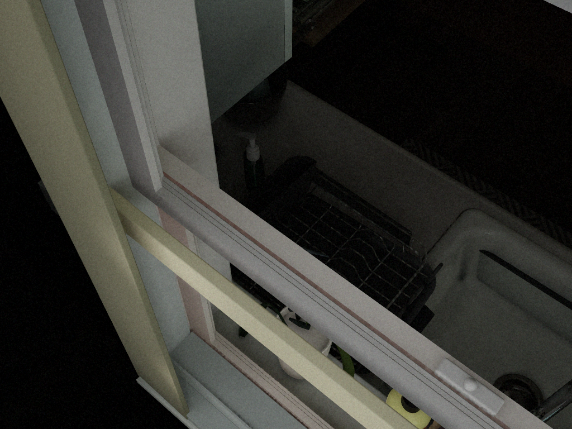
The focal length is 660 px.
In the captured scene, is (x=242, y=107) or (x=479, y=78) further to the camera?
(x=479, y=78)

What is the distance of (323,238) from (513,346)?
512mm

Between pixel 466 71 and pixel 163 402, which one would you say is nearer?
pixel 163 402

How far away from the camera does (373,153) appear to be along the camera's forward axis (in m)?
1.592

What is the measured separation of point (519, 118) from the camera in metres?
2.864

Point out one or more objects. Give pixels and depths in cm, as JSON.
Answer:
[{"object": "dish rack", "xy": [401, 231], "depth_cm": 135.3}]

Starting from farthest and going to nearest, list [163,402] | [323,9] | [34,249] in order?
[34,249]
[323,9]
[163,402]

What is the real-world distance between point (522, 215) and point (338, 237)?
1393mm

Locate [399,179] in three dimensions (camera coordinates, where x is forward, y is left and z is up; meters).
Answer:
(1.548, -0.265, 0.081)

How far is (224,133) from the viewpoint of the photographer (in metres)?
1.630

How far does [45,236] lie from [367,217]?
132.3 centimetres

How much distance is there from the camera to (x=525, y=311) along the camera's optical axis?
1.527 meters

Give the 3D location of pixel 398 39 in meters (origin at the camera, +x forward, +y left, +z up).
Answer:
(3.021, -0.512, 0.797)

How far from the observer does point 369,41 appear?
2.966 meters

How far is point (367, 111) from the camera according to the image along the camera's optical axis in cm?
288.9

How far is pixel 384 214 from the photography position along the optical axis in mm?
1350

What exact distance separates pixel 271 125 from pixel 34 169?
650mm

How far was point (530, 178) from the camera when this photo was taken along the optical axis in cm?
268.2
